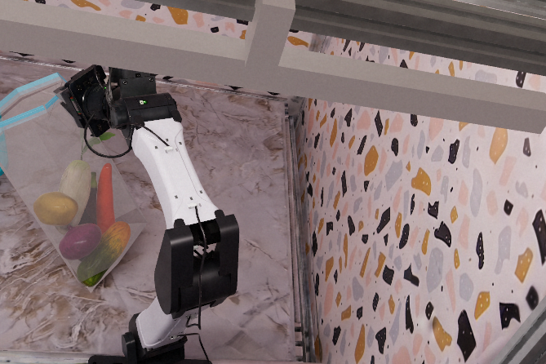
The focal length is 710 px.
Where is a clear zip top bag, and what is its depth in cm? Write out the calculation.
Location: (53, 206)
Endpoints: (11, 91), (123, 256)
Apparent size = √((123 − 11)² + (256 − 91)²) = 199 px
Physical size ≈ 34.7 cm
Depth = focal length × physical size / apparent size = 710 × 34.7 / 199 = 123.8 cm
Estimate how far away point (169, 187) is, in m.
0.92
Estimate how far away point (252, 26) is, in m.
0.45
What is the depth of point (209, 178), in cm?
155.9
